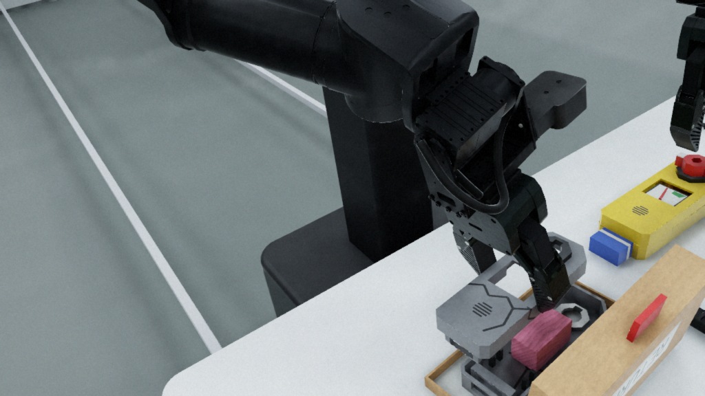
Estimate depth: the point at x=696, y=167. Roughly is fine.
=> That's 81 cm.
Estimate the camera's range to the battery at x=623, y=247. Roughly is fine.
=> I'd say 76 cm.
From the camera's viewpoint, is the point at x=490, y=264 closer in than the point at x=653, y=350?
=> No.
